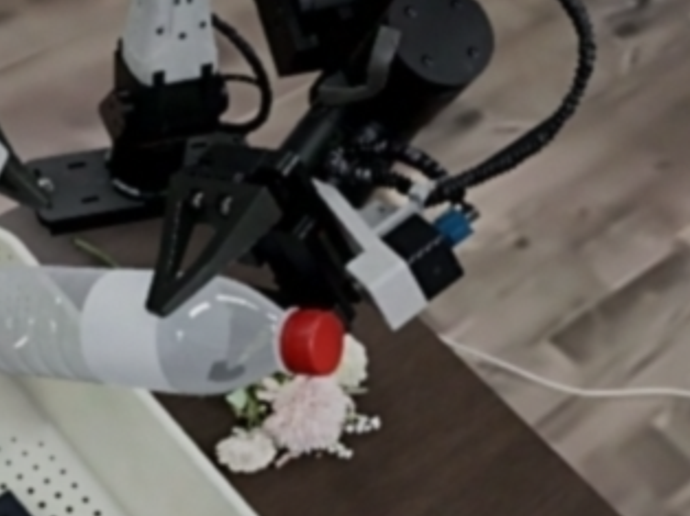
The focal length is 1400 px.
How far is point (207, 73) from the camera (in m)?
1.065
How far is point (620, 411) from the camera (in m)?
2.102
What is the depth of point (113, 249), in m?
1.169
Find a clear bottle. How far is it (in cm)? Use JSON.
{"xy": [40, 301], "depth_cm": 74.2}
